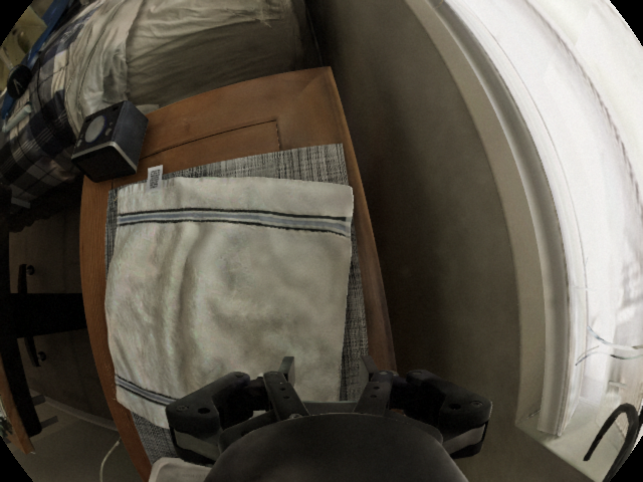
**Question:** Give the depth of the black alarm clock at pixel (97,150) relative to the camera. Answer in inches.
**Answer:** Depth: 8.6 inches.

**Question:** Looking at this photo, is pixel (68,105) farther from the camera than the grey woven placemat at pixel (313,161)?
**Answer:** Yes.

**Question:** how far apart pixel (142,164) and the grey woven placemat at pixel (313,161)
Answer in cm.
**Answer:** Around 23.9 centimetres.

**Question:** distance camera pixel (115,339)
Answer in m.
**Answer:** Close to 0.245 metres.

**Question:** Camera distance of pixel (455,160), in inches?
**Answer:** I'd say 8.2 inches.

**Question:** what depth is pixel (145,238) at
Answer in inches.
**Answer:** Estimated at 10.2 inches.

